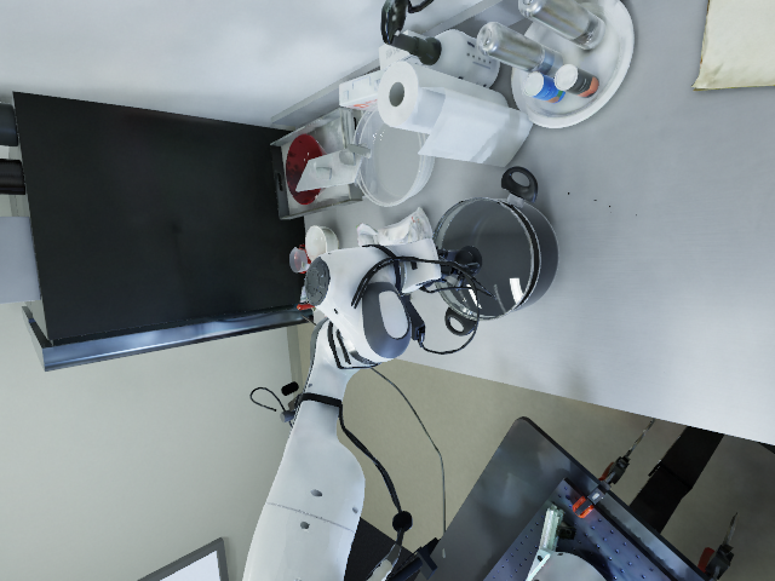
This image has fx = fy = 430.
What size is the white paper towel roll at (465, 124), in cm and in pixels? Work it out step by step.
Real size ≈ 31.6 cm
Endpoints: (377, 96), (521, 143)
Apparent size = √((521 − 377)² + (143 − 96)²) = 151 px
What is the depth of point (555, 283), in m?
0.894
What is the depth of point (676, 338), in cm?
74.5
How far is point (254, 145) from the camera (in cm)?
151.6
